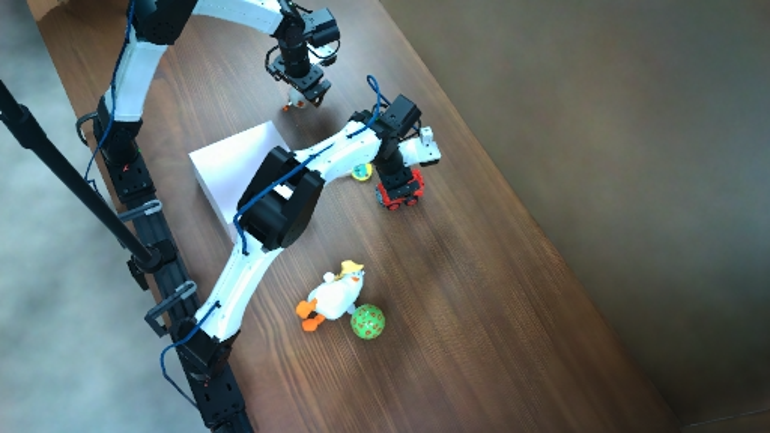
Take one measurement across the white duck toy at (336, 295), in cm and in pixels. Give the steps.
Actual size ≈ 14.3 cm
Edge pixels: (302, 318), (362, 278)
Size in pixels = √((362 − 302)² + (318 − 278)²) = 72 px
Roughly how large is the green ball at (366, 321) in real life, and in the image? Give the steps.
Actual size ≈ 6.5 cm
Edge pixels: (350, 321), (384, 321)
Size in pixels = 384 − 350 = 34 px
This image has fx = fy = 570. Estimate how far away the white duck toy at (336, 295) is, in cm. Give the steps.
Distance from the camera = focal length × actual size / size in pixels = 570 × 14.3 / 72 = 113.2 cm
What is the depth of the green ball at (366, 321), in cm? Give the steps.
Distance from the camera = focal length × actual size / size in pixels = 570 × 6.5 / 34 = 109.0 cm
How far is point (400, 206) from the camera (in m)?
1.28
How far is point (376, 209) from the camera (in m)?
1.27
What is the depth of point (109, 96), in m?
1.07
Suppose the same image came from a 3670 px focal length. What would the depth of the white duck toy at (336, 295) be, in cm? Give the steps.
Distance from the camera = focal length × actual size / size in pixels = 3670 × 14.3 / 72 = 728.9 cm
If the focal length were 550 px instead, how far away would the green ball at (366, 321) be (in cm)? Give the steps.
Distance from the camera = focal length × actual size / size in pixels = 550 × 6.5 / 34 = 105.1 cm
